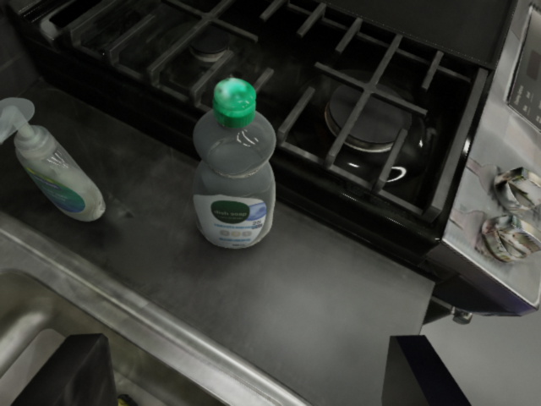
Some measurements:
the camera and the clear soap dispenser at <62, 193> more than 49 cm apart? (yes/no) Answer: No
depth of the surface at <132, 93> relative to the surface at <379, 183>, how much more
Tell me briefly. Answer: Just about 6.5 cm.
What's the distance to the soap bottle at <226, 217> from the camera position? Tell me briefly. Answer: About 36.4 cm.
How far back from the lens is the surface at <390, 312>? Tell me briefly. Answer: Roughly 41.7 cm.
